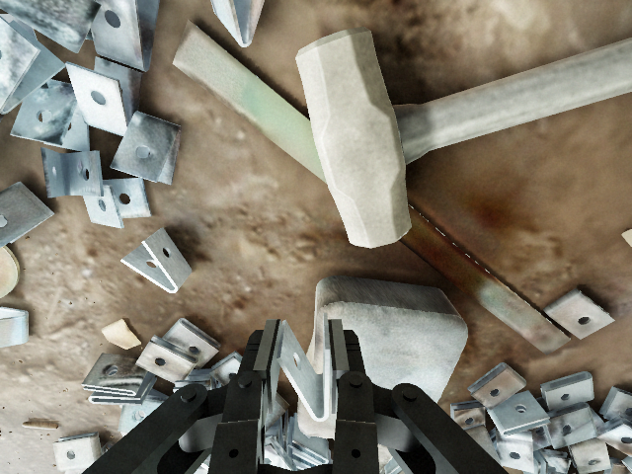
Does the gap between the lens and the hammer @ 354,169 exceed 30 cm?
no

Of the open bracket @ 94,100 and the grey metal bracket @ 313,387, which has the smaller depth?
Of the open bracket @ 94,100 and the grey metal bracket @ 313,387, the camera is closer to the grey metal bracket.

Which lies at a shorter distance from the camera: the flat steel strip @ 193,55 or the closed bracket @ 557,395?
Comparing the flat steel strip @ 193,55 with the closed bracket @ 557,395, the nearer to the camera is the flat steel strip.

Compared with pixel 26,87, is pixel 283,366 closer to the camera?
yes

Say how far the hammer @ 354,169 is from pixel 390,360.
Taking depth into account, the hammer @ 354,169 and pixel 390,360 are 14.2 cm apart.

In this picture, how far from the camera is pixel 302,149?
The range from the camera to pixel 302,149 is 21.9 cm.

